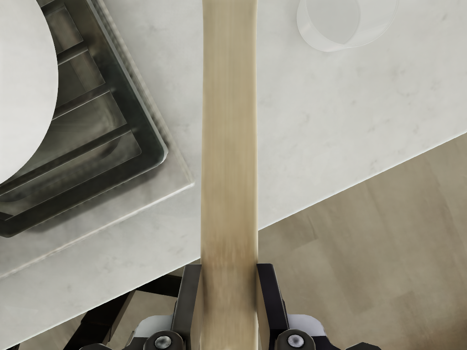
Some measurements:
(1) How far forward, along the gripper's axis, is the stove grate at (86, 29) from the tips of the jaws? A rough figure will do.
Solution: About 18 centimeters.
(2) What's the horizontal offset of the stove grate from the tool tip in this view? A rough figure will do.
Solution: Best guess: 11 centimeters left.
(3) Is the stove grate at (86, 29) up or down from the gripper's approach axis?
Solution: The gripper should go up.
